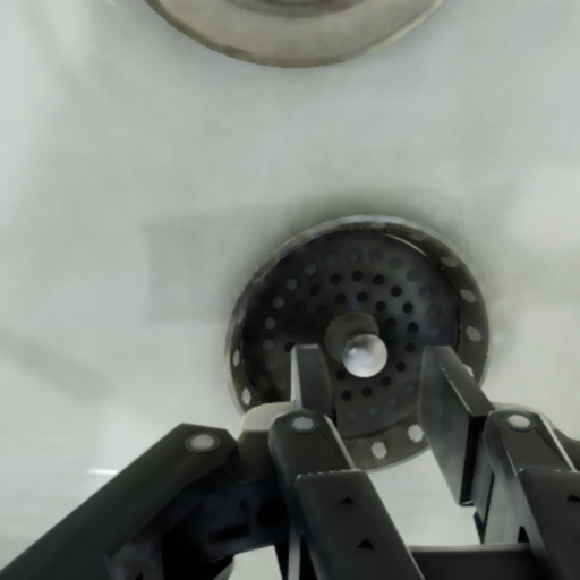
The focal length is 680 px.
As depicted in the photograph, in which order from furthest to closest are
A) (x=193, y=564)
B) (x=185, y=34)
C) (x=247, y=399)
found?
(x=247, y=399) → (x=185, y=34) → (x=193, y=564)

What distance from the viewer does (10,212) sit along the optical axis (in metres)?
0.206

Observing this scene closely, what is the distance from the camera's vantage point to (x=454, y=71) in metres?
0.199

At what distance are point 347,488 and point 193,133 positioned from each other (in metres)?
0.133

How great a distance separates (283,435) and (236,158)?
10.8 centimetres

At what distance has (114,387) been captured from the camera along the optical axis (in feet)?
0.757

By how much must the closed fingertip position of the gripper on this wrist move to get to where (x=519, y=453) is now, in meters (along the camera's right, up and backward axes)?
(0.019, -0.006, 0.056)

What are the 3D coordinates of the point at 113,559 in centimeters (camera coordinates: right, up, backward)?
(-2.4, -3.6, -9.0)

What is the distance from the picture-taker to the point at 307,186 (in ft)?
0.688

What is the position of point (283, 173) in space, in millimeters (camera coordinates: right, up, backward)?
(-2, 36, -208)

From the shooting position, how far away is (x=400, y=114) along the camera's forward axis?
0.203 meters

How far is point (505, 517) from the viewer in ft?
0.362

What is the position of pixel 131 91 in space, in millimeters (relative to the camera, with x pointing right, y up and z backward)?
(-46, 57, -195)

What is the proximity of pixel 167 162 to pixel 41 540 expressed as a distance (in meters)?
0.133

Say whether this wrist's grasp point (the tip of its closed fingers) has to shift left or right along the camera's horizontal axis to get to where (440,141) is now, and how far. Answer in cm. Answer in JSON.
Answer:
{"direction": "right", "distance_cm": 2.6}

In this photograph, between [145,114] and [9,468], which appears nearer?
[145,114]

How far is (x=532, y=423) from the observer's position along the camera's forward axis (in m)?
0.125

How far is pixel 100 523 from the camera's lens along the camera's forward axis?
0.316ft

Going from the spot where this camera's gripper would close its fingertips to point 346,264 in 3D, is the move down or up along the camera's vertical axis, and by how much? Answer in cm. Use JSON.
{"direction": "up", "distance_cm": 3.0}

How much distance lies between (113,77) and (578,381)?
0.183 meters

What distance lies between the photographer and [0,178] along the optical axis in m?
0.202

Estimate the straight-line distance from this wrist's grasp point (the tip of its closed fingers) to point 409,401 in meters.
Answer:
0.055

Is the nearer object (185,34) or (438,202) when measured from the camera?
(185,34)

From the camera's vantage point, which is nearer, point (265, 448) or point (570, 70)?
point (265, 448)

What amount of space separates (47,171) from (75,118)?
1.8 centimetres

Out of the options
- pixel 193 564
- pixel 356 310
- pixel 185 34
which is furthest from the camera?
pixel 356 310
